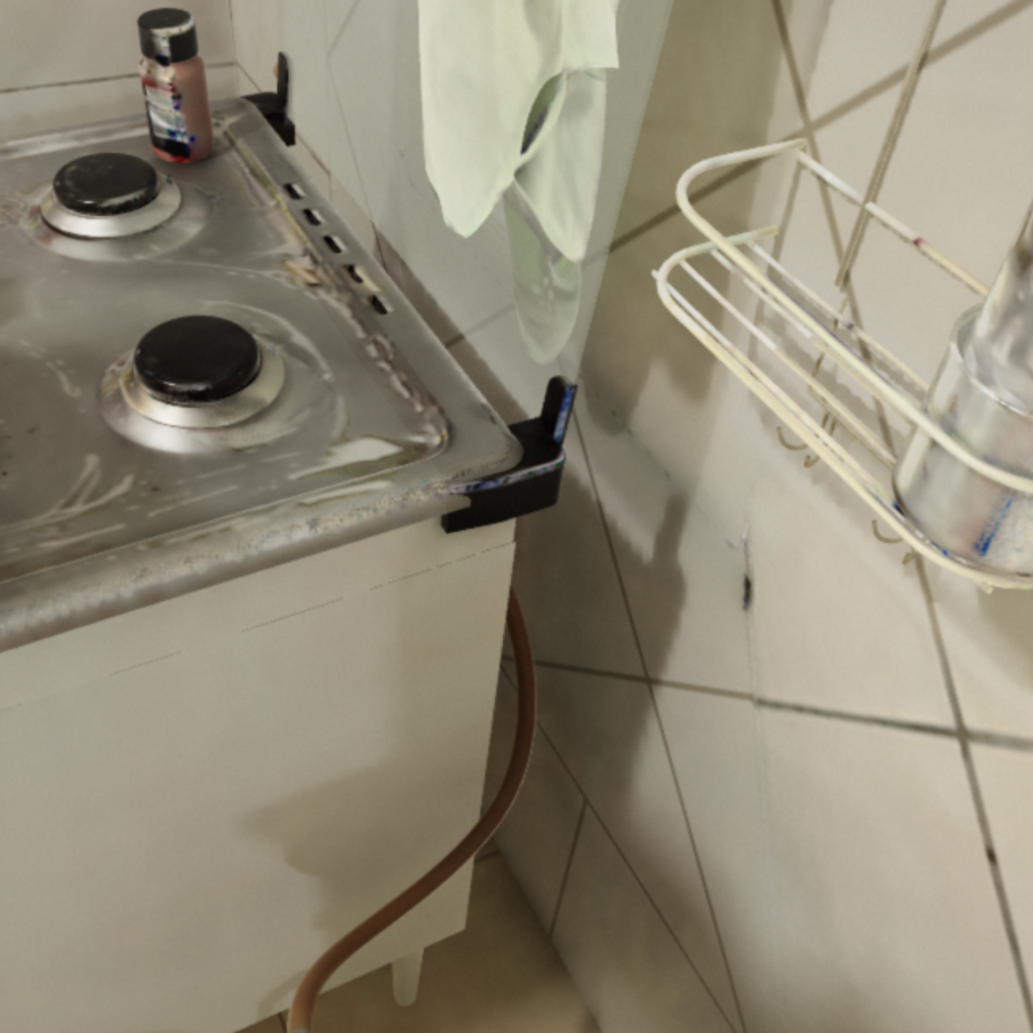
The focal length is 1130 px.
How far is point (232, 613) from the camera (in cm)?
66.6
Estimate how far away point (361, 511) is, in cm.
64.7
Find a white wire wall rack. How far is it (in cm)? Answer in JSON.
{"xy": [972, 460], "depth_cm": 43.1}
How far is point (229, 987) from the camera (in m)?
1.015
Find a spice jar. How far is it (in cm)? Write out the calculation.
Pixel: (184, 139)
Edge pixels: (171, 62), (182, 162)
Apparent span = √((182 - 171)² + (162 - 62)²) = 101 px
True span ≈ 7.7 cm
Depth = focal length · true span / apparent span = 1130 · 7.7 / 101 = 86.1 cm
